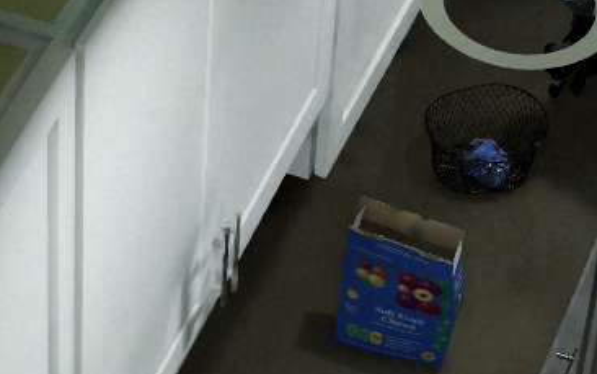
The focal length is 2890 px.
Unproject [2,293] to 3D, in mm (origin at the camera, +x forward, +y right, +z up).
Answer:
(2830, -290, -104)

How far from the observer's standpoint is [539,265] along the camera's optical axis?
4.535 metres

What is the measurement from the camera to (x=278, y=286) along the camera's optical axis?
4470 millimetres

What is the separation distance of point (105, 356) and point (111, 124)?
0.345m

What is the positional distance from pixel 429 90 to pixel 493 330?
1.788 feet

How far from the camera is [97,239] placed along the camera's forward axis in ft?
9.925

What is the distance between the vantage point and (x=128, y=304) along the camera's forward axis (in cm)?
323.5

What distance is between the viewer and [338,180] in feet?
15.244

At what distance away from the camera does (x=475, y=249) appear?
179.24 inches

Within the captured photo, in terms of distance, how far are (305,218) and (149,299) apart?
1278 mm

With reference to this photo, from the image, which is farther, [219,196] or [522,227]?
[522,227]

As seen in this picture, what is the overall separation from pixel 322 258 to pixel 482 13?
66.2 cm

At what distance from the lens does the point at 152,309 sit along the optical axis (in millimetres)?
3345

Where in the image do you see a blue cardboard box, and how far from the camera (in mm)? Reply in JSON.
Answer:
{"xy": [380, 309], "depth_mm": 4312}

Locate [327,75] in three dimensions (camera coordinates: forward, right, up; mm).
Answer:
(3860, 38, 148)

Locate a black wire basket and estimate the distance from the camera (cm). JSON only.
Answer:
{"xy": [449, 155], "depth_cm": 455.9}

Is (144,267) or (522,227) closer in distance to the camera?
(144,267)

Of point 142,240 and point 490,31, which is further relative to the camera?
point 490,31

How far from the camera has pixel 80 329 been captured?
3.073m
